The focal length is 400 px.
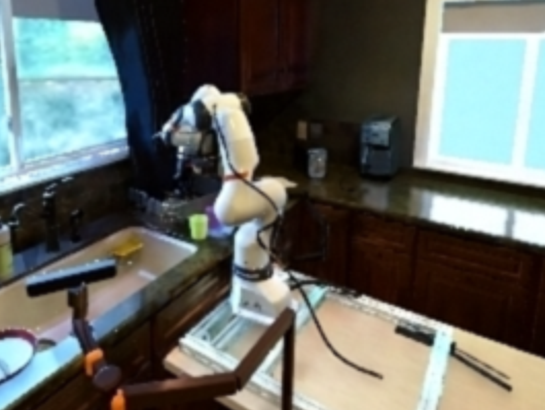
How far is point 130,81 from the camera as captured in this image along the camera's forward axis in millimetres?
1724

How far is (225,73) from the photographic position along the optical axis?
6.237 ft

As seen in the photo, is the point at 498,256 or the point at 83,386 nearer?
the point at 83,386

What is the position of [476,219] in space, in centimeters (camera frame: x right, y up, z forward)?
(91.1, 0.0, 201.9)

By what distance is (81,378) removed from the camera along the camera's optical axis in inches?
44.79

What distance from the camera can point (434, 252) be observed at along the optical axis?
2.046 m

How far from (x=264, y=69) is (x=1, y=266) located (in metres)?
1.492

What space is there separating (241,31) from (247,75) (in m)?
0.229

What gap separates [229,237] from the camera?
5.652ft

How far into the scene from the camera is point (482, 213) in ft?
6.858

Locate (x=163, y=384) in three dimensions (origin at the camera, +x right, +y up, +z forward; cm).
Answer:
(-20.6, -28.7, 78.2)

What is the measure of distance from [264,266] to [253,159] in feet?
1.097

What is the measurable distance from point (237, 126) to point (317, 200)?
3.549 feet

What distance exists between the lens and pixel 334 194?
2.229 metres

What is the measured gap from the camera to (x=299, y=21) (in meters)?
2.332

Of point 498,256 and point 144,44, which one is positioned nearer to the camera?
point 144,44
